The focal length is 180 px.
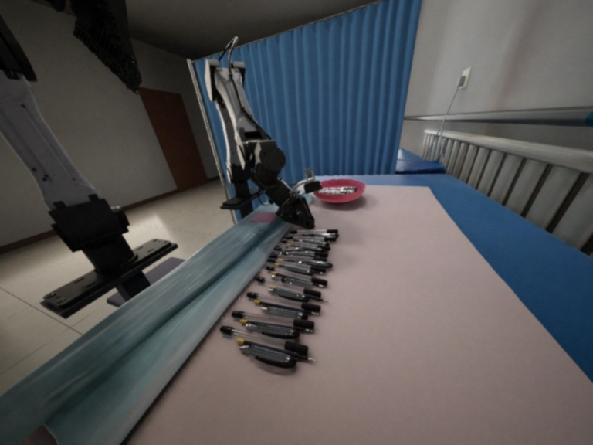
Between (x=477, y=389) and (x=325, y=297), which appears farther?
(x=325, y=297)

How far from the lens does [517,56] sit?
2.083ft

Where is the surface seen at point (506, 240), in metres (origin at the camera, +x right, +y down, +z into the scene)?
(0.445, 0.038, 0.373)

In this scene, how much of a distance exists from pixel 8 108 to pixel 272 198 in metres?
0.41

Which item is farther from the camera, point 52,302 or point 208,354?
point 52,302

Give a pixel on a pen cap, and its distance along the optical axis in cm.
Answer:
(277, 361), 20.1 cm

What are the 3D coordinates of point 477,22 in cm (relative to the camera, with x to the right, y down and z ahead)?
(93.1, -103.0, 90.7)

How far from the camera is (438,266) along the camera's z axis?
0.32 meters

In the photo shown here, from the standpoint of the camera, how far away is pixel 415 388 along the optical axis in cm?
17.9

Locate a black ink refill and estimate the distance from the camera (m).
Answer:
(255,322), 0.252 m

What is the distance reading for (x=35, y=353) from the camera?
1.01 metres

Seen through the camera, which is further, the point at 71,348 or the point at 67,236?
the point at 67,236

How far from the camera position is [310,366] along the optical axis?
204 millimetres

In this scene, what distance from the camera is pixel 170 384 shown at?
0.20 metres

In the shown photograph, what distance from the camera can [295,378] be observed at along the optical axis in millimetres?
195

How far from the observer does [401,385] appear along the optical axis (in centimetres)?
18.1

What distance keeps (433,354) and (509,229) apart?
41.3 centimetres

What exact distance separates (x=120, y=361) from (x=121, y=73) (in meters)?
0.30

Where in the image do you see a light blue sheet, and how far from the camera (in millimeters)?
[123,342], 205 millimeters

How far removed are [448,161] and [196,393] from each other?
1309 mm
